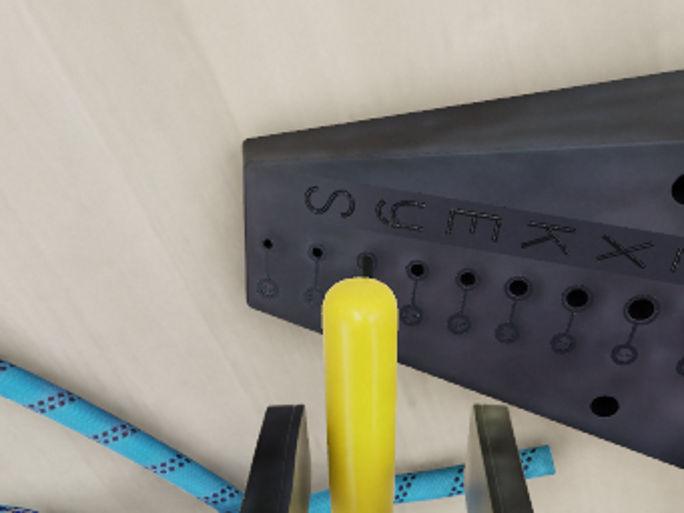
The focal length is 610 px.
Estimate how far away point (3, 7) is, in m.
0.173
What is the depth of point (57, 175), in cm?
20.0
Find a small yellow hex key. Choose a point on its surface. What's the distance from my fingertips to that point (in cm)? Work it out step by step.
Where the fingertips would meet: pixel (388, 440), depth ~ 11.9 cm
Small yellow hex key: pixel (350, 335), depth ~ 9.4 cm
Forward = object depth - fingertip depth = 9.4 - 11.9 = -2.5 cm
Right of the fingertips ~ -0.6 cm
Down from the fingertips ~ -2.0 cm
Straight-line distance = sqrt(forward**2 + right**2 + down**2) = sqrt((-2.5)**2 + (-0.6)**2 + (-2.0)**2) = 3.3 cm
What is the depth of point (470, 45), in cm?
17.8
